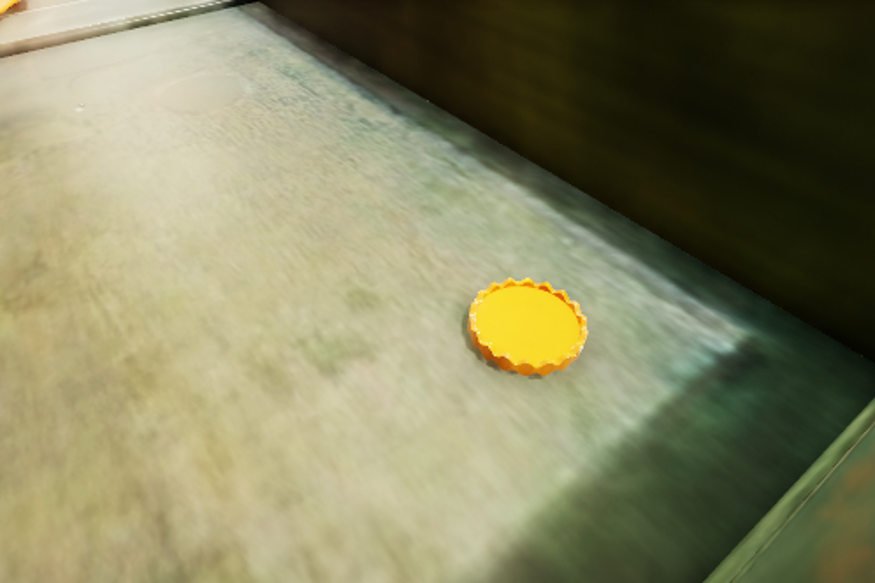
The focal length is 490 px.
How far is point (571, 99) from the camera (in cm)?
17.1
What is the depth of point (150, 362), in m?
0.14
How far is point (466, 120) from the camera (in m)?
0.22
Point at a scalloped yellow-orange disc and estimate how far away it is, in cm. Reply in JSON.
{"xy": [505, 318], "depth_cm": 13.9}
